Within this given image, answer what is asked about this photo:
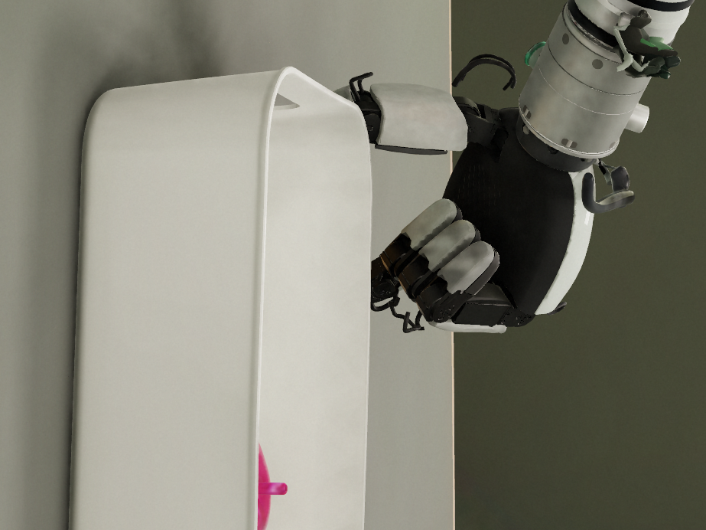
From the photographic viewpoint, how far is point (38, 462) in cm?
117.7

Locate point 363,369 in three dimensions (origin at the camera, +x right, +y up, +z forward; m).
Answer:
(0.006, -0.055, 1.385)

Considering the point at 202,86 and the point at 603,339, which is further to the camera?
the point at 603,339

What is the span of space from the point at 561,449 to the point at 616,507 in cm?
7.4

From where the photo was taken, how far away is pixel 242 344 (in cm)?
118.3

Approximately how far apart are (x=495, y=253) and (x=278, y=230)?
0.377 feet

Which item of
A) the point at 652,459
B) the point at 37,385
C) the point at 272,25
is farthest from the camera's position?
the point at 652,459

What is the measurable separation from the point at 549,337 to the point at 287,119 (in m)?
1.113

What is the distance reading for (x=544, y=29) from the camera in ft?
7.950

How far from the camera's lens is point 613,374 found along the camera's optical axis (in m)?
2.436

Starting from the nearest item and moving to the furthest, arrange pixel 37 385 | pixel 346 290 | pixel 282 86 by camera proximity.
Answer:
pixel 37 385 → pixel 282 86 → pixel 346 290

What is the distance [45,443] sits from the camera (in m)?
1.185

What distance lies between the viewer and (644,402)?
243.1 centimetres

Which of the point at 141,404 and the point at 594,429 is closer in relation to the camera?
the point at 141,404

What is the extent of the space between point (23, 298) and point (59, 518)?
0.366ft

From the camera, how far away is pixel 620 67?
1.301m

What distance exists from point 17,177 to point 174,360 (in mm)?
114

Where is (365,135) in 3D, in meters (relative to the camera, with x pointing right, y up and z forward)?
(0.006, 0.067, 1.377)

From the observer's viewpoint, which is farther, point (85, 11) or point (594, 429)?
point (594, 429)

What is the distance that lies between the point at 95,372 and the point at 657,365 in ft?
4.198

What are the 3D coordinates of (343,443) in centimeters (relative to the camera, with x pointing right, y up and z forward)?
(-0.5, -9.3, 138.2)

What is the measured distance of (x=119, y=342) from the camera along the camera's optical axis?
1206 mm

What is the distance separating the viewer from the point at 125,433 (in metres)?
1.202
